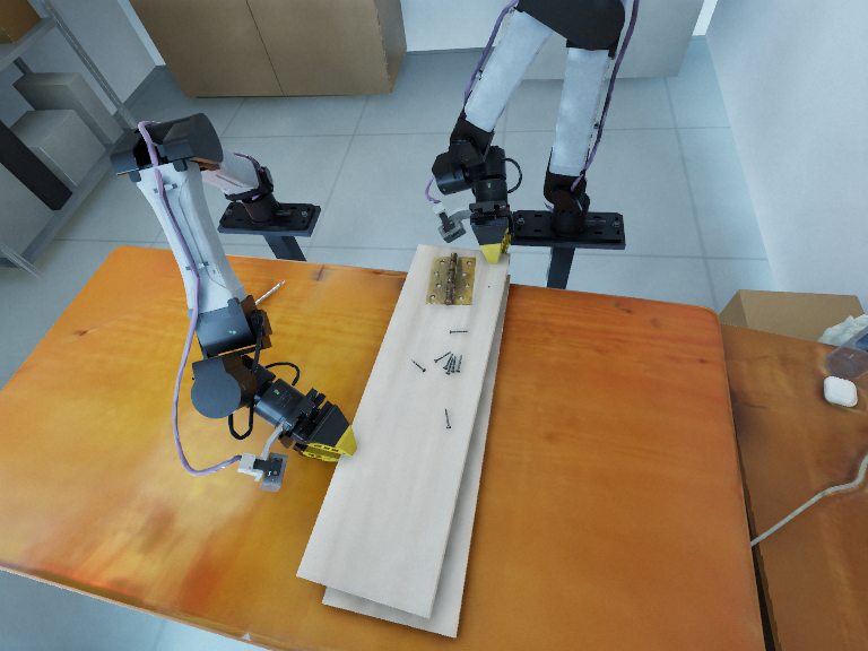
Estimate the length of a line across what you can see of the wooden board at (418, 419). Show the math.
Real size ≈ 17.0 cm
Edges: (360, 401), (471, 436)
Apparent size = √((471 - 360)² + (436 - 401)²) = 116 px
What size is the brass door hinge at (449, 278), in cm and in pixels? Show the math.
Real size ≈ 7.8 cm
Edges: (429, 277), (474, 281)
Apparent size = √((474 - 429)² + (281 - 277)²) = 45 px
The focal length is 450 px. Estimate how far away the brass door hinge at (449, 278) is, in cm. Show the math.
Distance = focal length × real size / apparent size = 450 × 7.8 / 45 = 78.0 cm
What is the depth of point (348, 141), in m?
2.369
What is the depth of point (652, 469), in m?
0.620
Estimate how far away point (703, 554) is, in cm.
56.1
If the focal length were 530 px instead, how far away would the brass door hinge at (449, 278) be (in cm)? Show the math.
Distance = focal length × real size / apparent size = 530 × 7.8 / 45 = 91.9 cm
